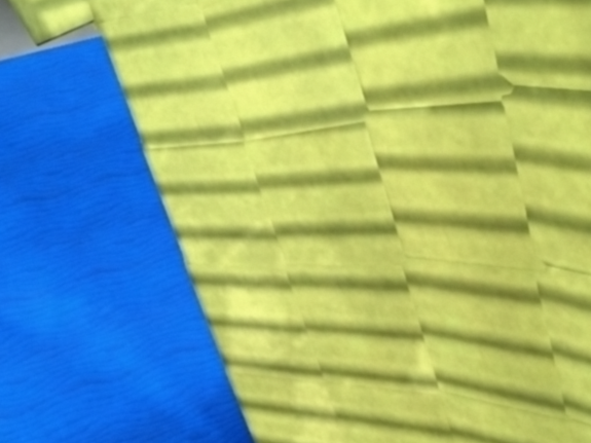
* **point 64,426 depth from viewpoint:** 28.3 in
* **3D dist point 409,140 to point 497,402:** 5.0 in
* **point 72,123 depth beyond point 413,266:** 13.8 in
* **how much farther point 196,282 is than the striped yellow cloth @ 414,204:** 5.1 in
* **point 409,140 camera depth:** 20.4 in
* **estimated 3D distance, the striped yellow cloth @ 414,204 to point 196,282:** 6.7 in
* **depth to point 201,429:** 28.9 in
* **viewer distance to point 497,402:** 21.9 in
